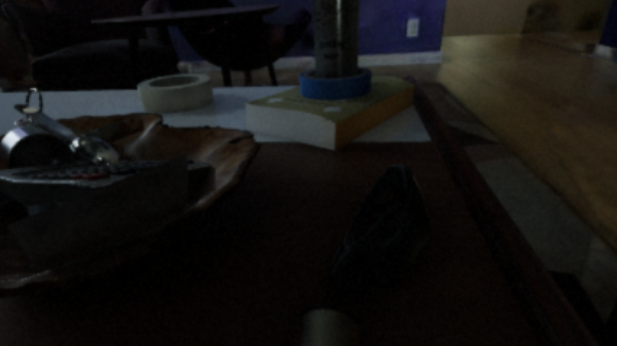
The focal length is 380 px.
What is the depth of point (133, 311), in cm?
22.4
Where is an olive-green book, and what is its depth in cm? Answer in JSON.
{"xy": [264, 112], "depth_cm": 46.6}
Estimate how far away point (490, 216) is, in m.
0.27
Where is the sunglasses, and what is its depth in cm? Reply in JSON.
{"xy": [359, 259], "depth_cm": 21.7}
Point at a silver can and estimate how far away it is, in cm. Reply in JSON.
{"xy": [333, 29], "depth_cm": 45.7}
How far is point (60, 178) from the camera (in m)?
0.25
